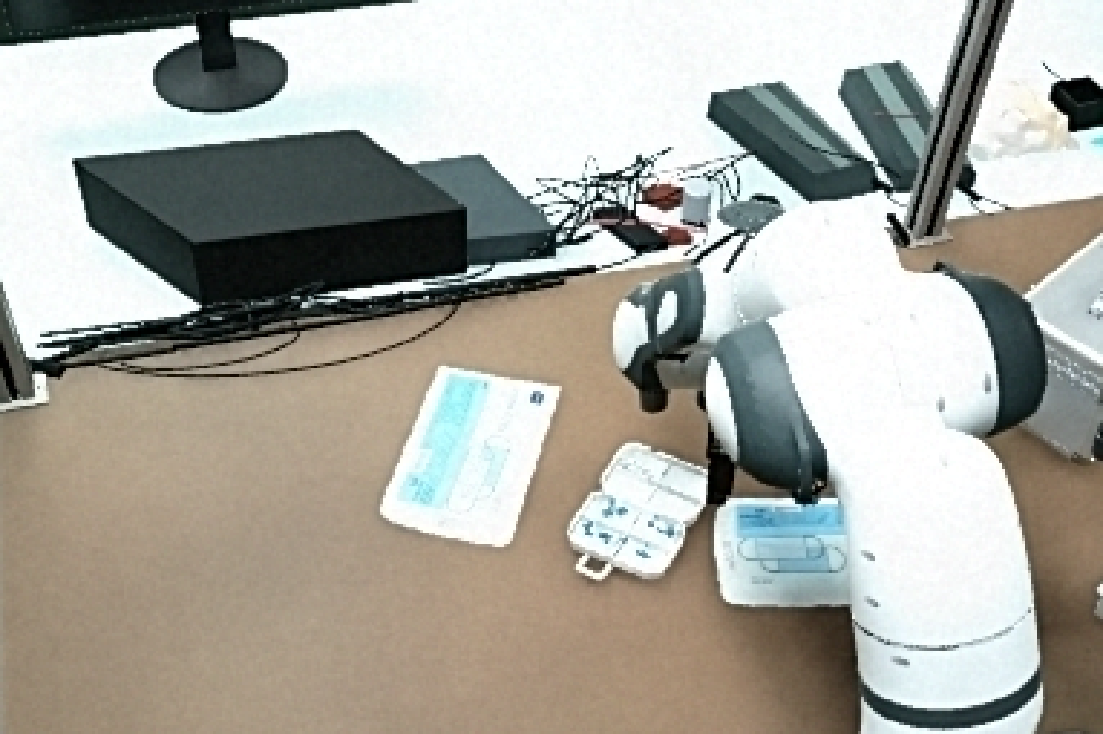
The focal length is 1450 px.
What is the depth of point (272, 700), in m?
1.40
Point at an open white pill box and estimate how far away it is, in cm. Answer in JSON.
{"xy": [629, 531], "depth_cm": 156.1}
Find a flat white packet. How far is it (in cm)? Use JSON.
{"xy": [479, 415], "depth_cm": 167.5}
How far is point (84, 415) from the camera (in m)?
1.66
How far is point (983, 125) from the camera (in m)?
2.13
